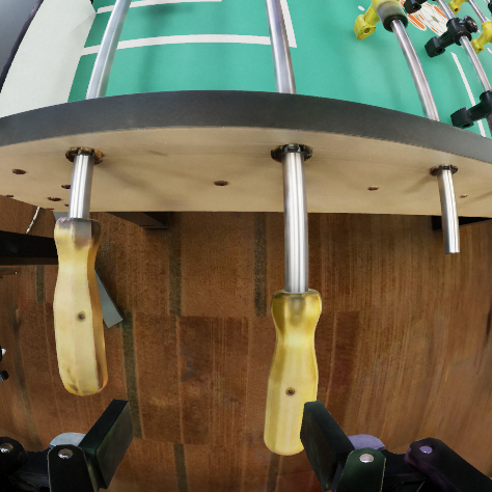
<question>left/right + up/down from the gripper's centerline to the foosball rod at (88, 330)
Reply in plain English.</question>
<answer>Pointing the fingers straight at the foosball rod at (88, 330) calls for a shift of 8.5 centimeters to the left and 2.1 centimeters up.</answer>
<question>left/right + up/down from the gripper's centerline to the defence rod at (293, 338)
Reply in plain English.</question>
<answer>Pointing the fingers straight at the defence rod at (293, 338) calls for a shift of 4.6 centimeters to the right and 1.9 centimeters up.</answer>
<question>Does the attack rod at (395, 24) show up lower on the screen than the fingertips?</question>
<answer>No.</answer>
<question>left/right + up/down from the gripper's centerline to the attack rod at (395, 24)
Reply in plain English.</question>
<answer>Pointing the fingers straight at the attack rod at (395, 24) calls for a shift of 19.5 centimeters to the right and 31.5 centimeters up.</answer>
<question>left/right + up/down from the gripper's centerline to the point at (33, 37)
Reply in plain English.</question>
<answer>Pointing the fingers straight at the point at (33, 37) calls for a shift of 18.0 centimeters to the left and 27.1 centimeters up.</answer>
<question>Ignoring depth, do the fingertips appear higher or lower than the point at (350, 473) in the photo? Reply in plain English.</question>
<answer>In the photo, the fingertips appear higher than the point at (350, 473).</answer>
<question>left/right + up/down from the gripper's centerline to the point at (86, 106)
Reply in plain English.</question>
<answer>Pointing the fingers straight at the point at (86, 106) calls for a shift of 8.4 centimeters to the left and 16.4 centimeters up.</answer>
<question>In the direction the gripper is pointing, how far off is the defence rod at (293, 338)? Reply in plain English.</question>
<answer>In the pointing direction, the distance still to close between the jaws and the defence rod at (293, 338) is 5.2 centimeters.</answer>
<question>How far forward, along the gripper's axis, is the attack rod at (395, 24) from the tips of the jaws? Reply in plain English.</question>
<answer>The gripper's remaining advance to be level with the attack rod at (395, 24) is 6.7 centimeters.</answer>
